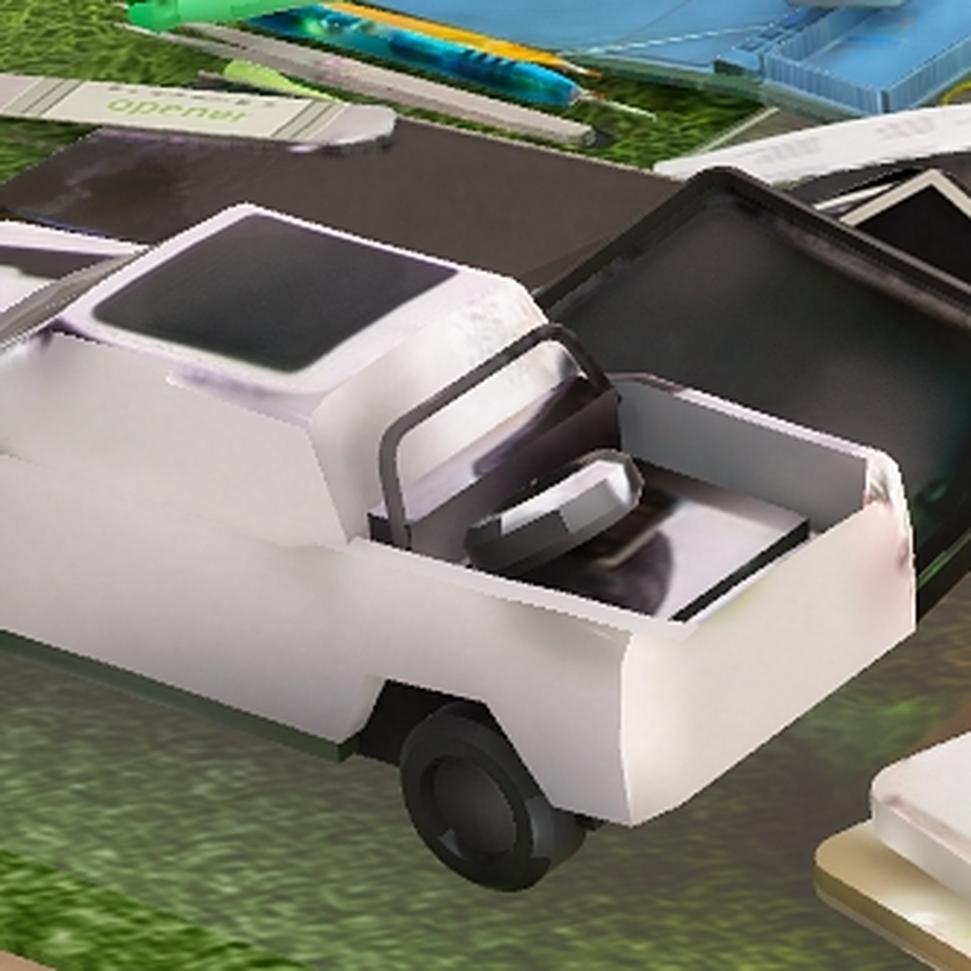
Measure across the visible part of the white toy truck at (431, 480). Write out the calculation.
Actual size ≈ 10.4 cm
Opposite edges: (304, 752), (521, 289)
Size in the image = √((521 − 304)² + (752 − 289)²) = 511 px
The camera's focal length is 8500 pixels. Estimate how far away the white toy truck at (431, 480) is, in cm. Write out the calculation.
Distance from the camera = focal length × actual size ÷ size in the image = 8500 × 10.4 ÷ 511 = 173.0 cm
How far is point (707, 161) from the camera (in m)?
1.953
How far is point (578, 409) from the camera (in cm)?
171.3
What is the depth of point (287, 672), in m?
1.691
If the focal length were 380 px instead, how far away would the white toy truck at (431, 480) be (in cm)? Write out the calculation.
Distance from the camera = focal length × actual size ÷ size in the image = 380 × 10.4 ÷ 511 = 7.7 cm
